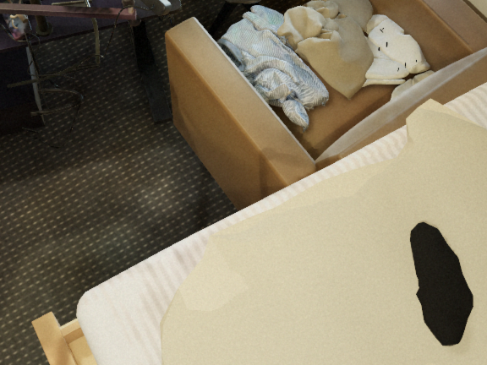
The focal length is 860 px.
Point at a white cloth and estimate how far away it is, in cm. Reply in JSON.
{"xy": [407, 51], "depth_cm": 260.2}
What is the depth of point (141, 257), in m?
2.773
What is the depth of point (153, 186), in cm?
290.1
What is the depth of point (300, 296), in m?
1.495
